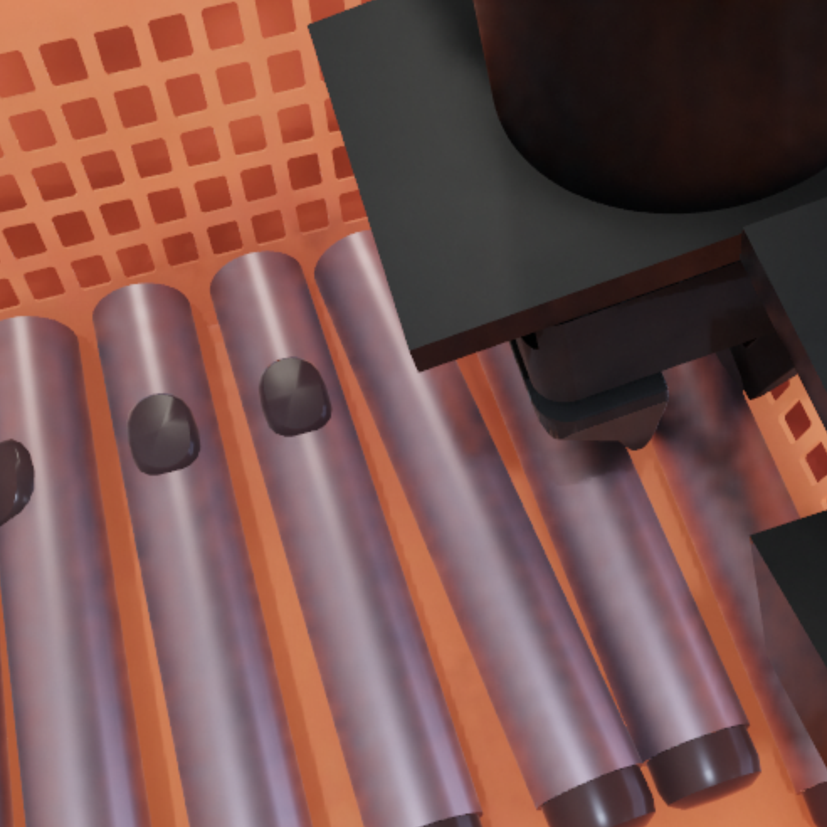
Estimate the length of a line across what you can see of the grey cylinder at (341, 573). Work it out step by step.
Physical size ≈ 2.2 cm
Opposite edges: (296, 589), (398, 555)
Size in pixels = sqrt((398 - 296)^2 + (589 - 555)^2) = 108 px
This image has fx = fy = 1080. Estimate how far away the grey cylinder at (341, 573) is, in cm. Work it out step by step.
Distance = focal length * physical size / size in pixels = 1080 * 2.2 / 108 = 22.0 cm
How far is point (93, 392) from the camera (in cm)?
26.0
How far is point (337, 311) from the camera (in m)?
0.247
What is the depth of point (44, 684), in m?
0.205
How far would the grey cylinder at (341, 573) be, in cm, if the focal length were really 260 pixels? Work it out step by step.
Distance = focal length * physical size / size in pixels = 260 * 2.2 / 108 = 5.3 cm
